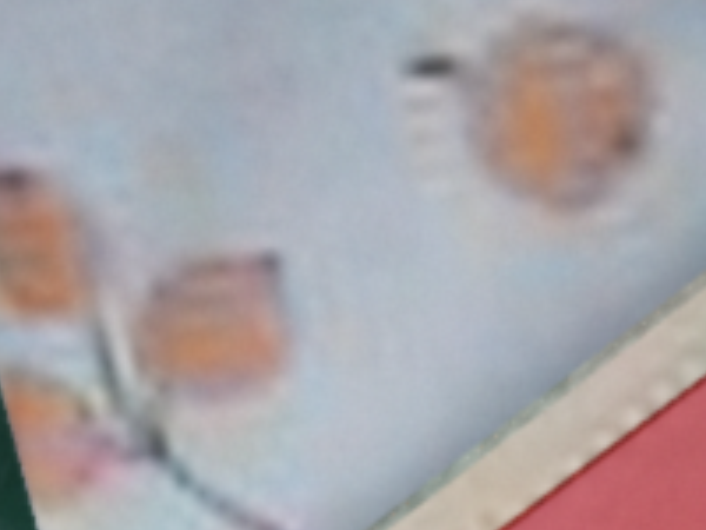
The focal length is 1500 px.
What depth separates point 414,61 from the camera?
190mm

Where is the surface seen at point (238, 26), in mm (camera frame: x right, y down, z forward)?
(-14, -30, 193)

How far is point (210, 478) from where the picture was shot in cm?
21.2

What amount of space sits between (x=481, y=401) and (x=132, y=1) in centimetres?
6.8

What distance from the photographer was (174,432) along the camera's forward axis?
21.1cm

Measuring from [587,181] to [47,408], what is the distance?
7.9 cm

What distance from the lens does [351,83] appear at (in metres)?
0.19

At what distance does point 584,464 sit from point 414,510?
2.3 cm

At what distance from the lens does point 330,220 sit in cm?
19.9

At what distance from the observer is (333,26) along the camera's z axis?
0.19 m

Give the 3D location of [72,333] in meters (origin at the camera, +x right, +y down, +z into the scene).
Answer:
(-0.036, 0.009, 0.210)

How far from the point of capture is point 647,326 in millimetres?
189

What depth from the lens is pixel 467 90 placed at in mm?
190

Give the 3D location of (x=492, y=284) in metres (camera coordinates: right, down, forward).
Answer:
(0.018, 0.003, 0.197)

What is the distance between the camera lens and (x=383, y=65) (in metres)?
0.19
